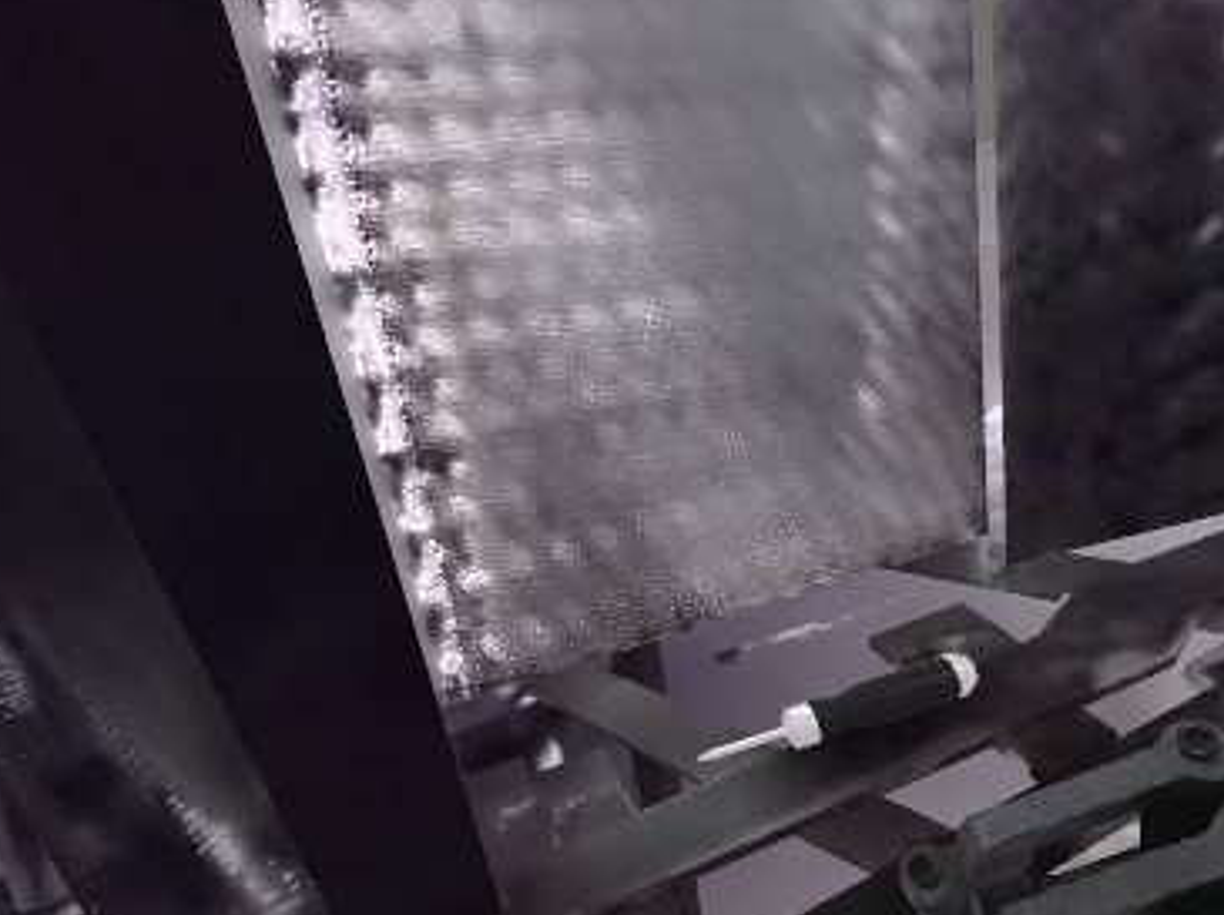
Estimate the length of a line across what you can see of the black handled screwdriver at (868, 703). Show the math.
Physical size ≈ 10.3 cm
Endpoints: (697, 760), (975, 668)
Apparent size = √((975 - 697)² + (760 - 668)²) = 293 px
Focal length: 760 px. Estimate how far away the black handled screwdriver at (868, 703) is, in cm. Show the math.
Distance from the camera = focal length · physical size / apparent size = 760 · 10.3 / 293 = 26.7 cm
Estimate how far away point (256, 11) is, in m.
0.142
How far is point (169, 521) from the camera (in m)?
0.149
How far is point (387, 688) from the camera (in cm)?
18.1
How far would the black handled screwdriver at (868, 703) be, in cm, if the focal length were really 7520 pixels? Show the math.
Distance from the camera = focal length · physical size / apparent size = 7520 · 10.3 / 293 = 264.4 cm
